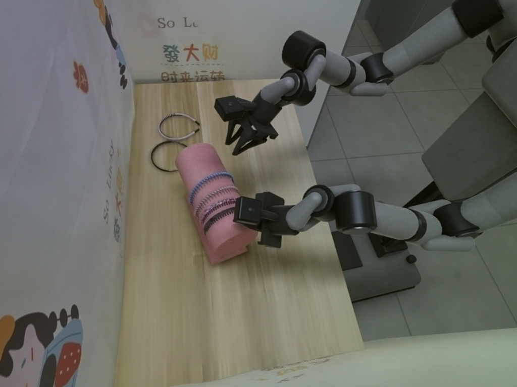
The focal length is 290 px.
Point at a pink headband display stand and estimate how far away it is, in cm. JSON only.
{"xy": [220, 243], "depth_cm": 62.5}
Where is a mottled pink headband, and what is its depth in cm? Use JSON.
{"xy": [217, 203], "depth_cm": 64.9}
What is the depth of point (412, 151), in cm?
202.9
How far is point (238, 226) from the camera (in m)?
0.63
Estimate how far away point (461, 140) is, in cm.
73.8
